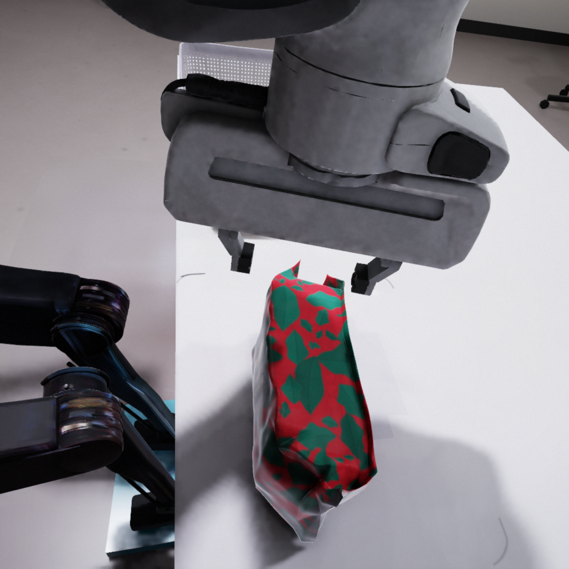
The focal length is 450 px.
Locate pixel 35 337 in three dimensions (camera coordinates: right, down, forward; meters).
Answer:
(-0.423, 0.089, 0.769)

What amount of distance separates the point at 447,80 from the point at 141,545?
3.429ft

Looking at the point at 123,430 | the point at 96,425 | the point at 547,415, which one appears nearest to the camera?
the point at 547,415

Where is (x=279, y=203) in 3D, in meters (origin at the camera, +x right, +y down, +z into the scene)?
(-0.003, -0.050, 0.280)

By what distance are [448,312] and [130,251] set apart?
1.273 m

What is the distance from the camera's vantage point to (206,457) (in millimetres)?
391

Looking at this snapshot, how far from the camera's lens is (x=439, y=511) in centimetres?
39.0

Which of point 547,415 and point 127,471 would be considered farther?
point 127,471

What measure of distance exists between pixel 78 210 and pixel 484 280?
151.8 cm

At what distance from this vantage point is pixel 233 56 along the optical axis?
705 millimetres

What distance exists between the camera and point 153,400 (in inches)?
35.67

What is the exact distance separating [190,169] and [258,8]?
4.98 inches

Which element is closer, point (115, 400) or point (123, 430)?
point (115, 400)

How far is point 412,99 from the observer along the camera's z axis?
0.209 m

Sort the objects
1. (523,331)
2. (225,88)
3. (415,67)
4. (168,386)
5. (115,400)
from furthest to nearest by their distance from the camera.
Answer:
(168,386) → (115,400) → (523,331) → (225,88) → (415,67)

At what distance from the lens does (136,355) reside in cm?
130.8

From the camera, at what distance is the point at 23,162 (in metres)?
1.824

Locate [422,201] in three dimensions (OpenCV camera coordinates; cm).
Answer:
(8.3, -5.0, 27.2)

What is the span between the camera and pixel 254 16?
6.22 inches

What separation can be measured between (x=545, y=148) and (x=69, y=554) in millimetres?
1296

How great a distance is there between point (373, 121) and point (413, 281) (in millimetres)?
398

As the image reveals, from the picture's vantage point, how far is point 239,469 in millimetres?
388

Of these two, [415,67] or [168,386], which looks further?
[168,386]
